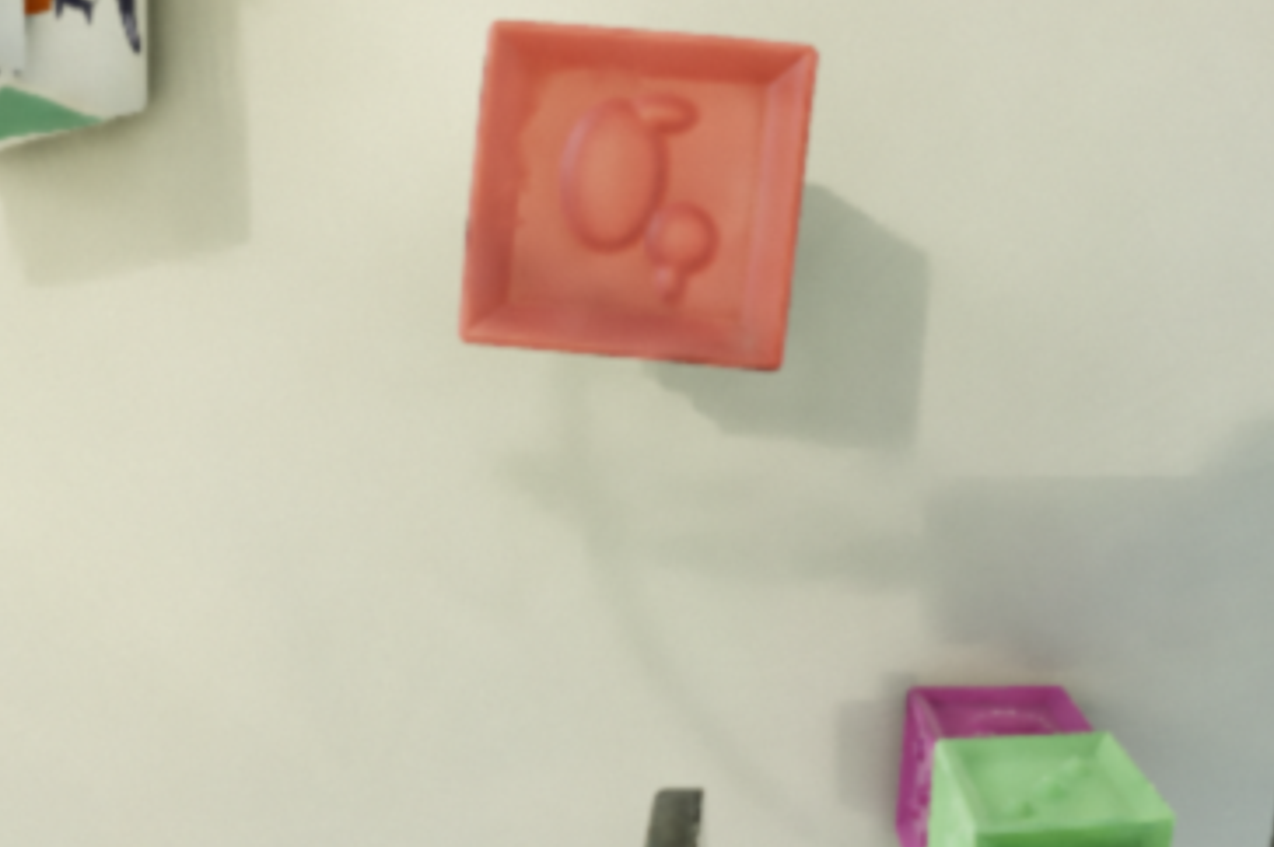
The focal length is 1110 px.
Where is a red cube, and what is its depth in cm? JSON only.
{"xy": [593, 211], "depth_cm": 17.4}
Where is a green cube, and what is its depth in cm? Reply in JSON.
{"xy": [1020, 820], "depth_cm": 26.6}
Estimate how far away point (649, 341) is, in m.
0.177
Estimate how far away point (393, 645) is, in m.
0.352
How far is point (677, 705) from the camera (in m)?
0.360
